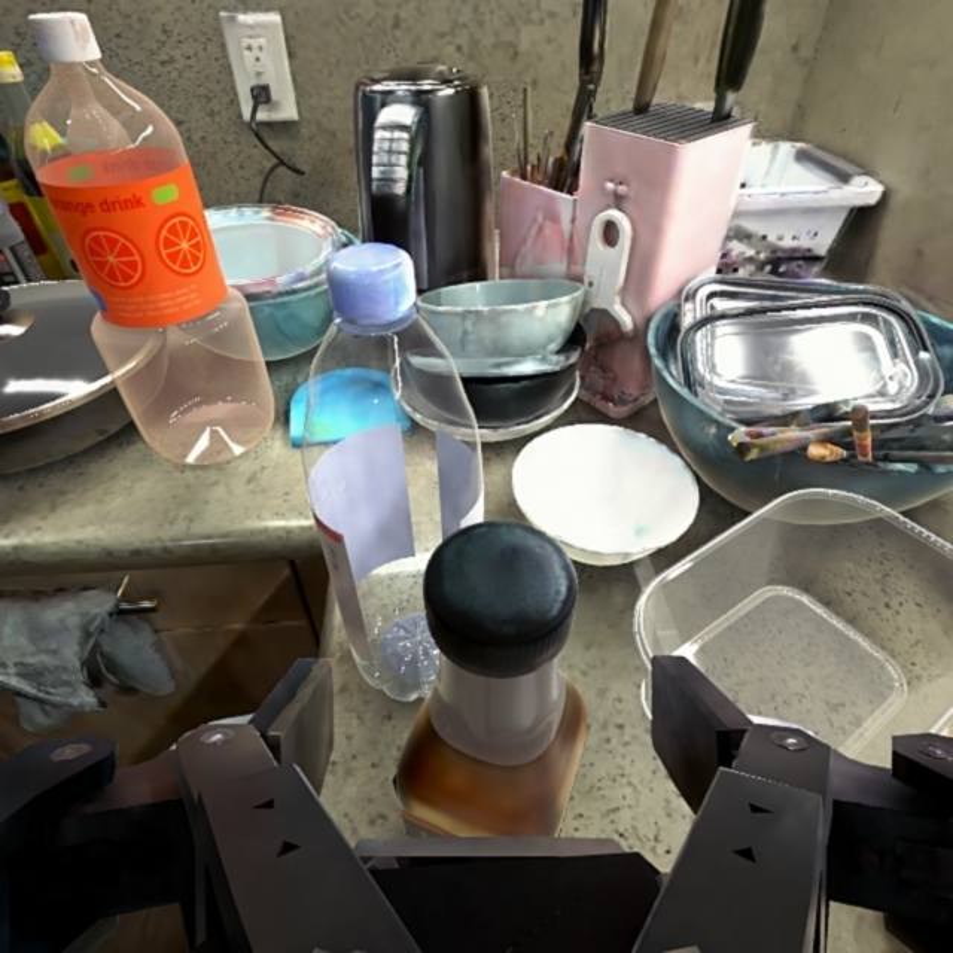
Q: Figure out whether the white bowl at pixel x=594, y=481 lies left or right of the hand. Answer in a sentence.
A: To grasp the white bowl at pixel x=594, y=481, the jaws have to slide right.
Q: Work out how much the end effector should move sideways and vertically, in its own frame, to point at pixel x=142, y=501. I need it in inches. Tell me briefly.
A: Move 10.9 inches left and 0.8 inches up.
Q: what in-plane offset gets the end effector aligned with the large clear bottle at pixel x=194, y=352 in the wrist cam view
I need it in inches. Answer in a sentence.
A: In the plane normal to the approach direction, the tool must move to align with the large clear bottle at pixel x=194, y=352 by 8.4 inches left and 5.2 inches up.
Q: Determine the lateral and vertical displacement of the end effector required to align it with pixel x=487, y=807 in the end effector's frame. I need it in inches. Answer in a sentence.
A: Centering the claw on pixel x=487, y=807 means moving it 0.0 inches left and 2.3 inches down.
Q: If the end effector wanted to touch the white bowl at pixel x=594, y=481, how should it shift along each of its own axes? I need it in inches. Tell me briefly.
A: You'd move 3.5 inches right, 1.4 inches up and 12.6 inches forward.
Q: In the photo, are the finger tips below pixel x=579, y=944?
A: Nope.
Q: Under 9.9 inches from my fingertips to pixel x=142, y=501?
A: Nope.
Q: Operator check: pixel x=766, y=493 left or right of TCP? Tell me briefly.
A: Relative to my fingers, pixel x=766, y=493 is on my right.
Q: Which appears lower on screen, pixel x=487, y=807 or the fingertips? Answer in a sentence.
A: Pixel x=487, y=807 is lower in the picture.
